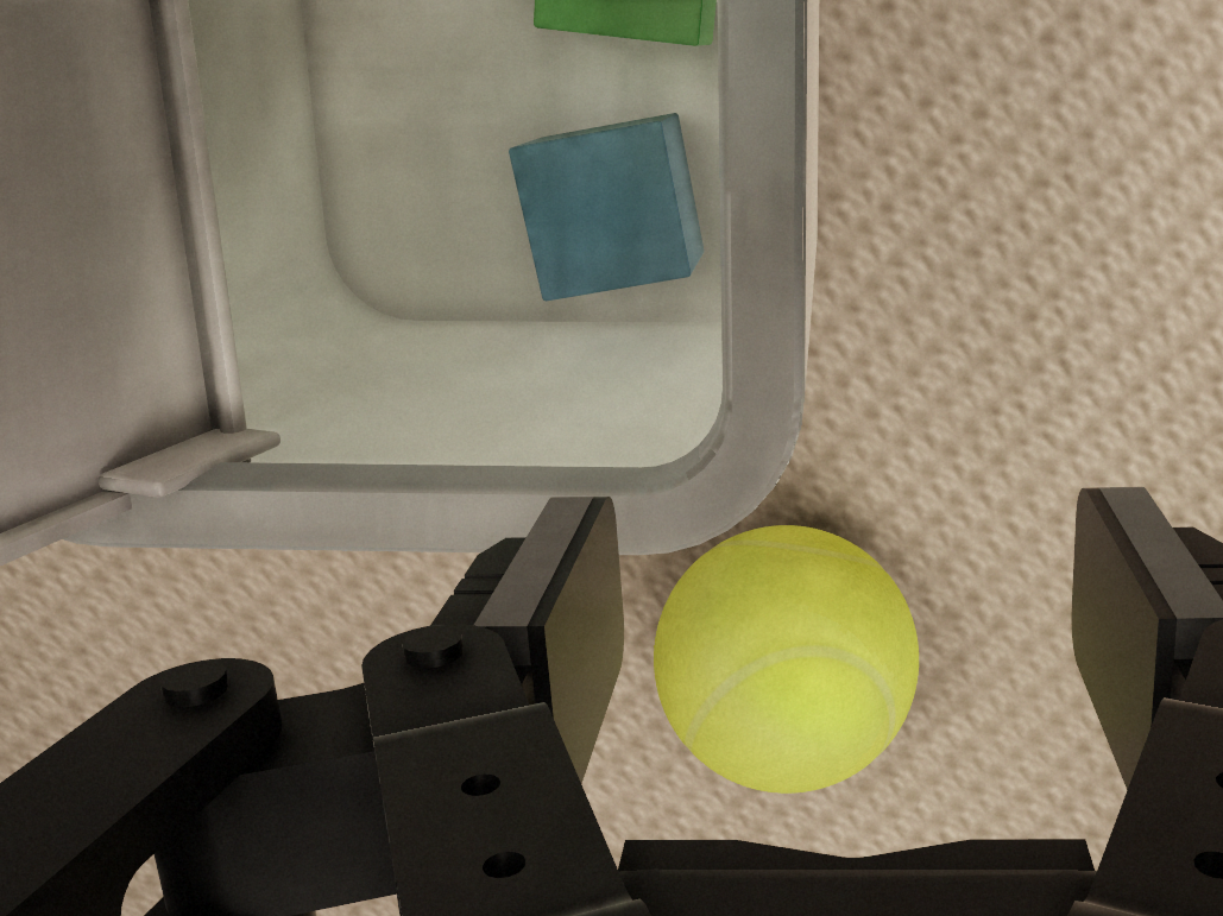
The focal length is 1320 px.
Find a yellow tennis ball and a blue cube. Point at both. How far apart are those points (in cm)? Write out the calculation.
Yellow tennis ball: at (771, 624), depth ≈ 30.4 cm
Blue cube: at (588, 221), depth ≈ 29.7 cm
Difference across the image ≈ 10.1 cm
Depth difference = 30.4 − 29.7 = 0.7 cm
Total distance = √(difference across the image² + depth difference²) = √(10.1² + 0.7²) = 10.1 cm
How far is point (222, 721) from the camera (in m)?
0.103
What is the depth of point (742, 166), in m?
0.174
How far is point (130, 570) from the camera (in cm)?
37.5
